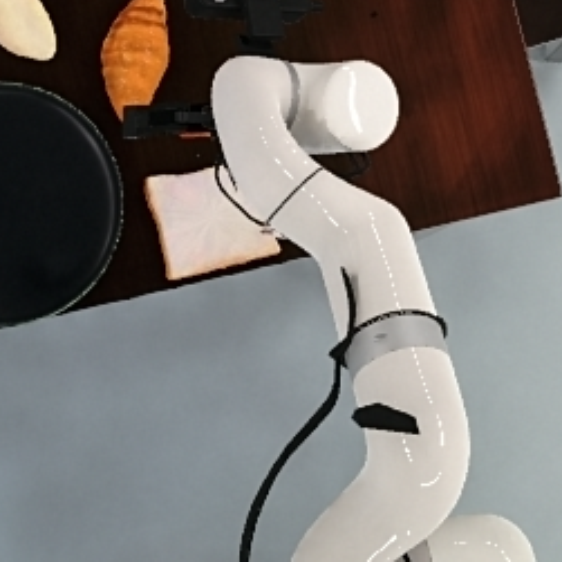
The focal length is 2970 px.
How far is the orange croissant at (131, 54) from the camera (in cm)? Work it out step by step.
Real size ≈ 7.1 cm
Edge pixels: (100, 54), (167, 54)
Apparent size = 167 - 100 = 67 px
Distance = focal length × real size / apparent size = 2970 × 7.1 / 67 = 314.7 cm
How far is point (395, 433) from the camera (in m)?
2.56
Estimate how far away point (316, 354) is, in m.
3.96
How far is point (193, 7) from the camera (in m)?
2.90
